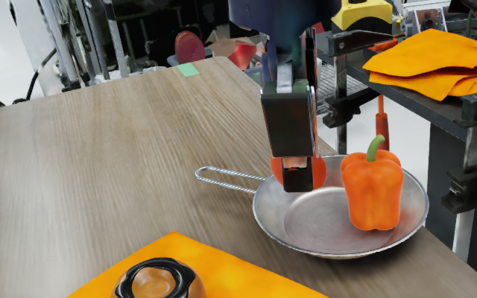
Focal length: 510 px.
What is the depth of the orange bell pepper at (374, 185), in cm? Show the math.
Real size: about 6.4 cm
Endpoints: (367, 149), (383, 230)
Size in the image = sqrt((383 - 367)^2 + (230 - 149)^2) = 83 px
Depth = focal length * real size / size in the image = 510 * 6.4 / 83 = 39.3 cm
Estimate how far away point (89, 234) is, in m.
0.45
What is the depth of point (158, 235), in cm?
43.2
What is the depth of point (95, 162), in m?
0.56
